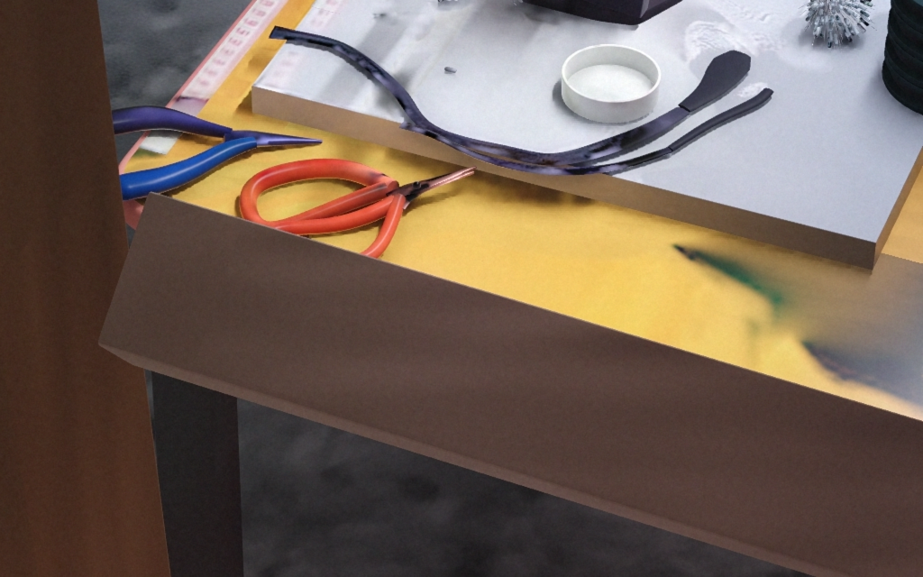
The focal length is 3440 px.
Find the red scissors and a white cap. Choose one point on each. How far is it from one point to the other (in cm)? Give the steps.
Red scissors: pixel (374, 191), depth ≈ 173.1 cm
White cap: pixel (633, 77), depth ≈ 179.4 cm
Gap in the image plane ≈ 14.7 cm
Depth gap = 179.4 - 173.1 = 6.3 cm
Straight-line distance = √(gap in the image plane² + depth gap²) = √(14.7² + 6.3²) = 16.0 cm
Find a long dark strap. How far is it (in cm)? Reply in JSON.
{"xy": [729, 68], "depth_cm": 180.0}
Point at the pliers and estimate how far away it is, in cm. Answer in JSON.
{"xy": [159, 120], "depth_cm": 177.5}
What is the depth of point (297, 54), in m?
1.809
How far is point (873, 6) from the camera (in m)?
1.853
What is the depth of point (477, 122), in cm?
176.5
